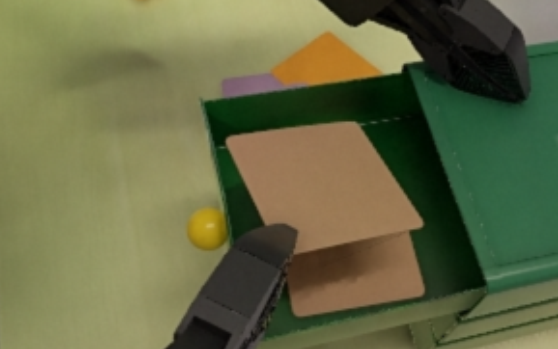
Query: i need the depth for the point at column 213, row 226
A: 41.7 cm
B: 27.1 cm
Result: A
Query: Tell me: the brown card at pixel column 346, row 168 or the point at column 246, row 324, which is nearer the camera?
A: the point at column 246, row 324
B: the brown card at pixel column 346, row 168
Result: A
Query: What's the camera-distance offset of the point at column 224, row 124 beyond the point at column 226, row 284?
A: 62.5 cm
B: 19.6 cm
C: 35.0 cm
Result: B
Query: Given the point at column 334, row 251 and the point at column 263, row 184, return the one farther from the camera.
A: the point at column 263, row 184
B: the point at column 334, row 251
Result: B
Query: Compute the depth of the point at column 479, row 178 in camera coordinates.
A: 8.9 cm
B: 41.0 cm
C: 19.1 cm
D: 4.1 cm
Result: B
Query: How distant is the brown card at pixel column 346, row 168 from the point at column 263, row 184?
A: 5.7 cm
B: 11.9 cm
Result: A
